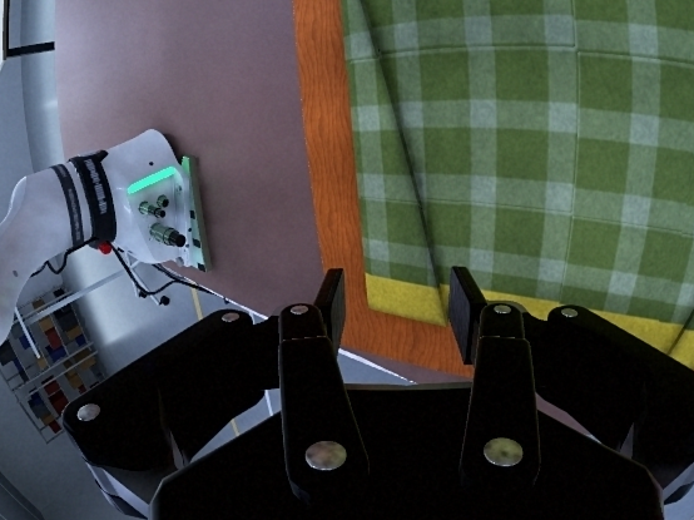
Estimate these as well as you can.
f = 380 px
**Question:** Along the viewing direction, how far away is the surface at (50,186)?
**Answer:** approximately 35.7 centimetres

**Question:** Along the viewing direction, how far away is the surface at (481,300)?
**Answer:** approximately 10.7 centimetres

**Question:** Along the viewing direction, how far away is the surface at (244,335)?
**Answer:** approximately 9.6 centimetres

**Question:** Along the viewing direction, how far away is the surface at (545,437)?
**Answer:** approximately 5.3 centimetres

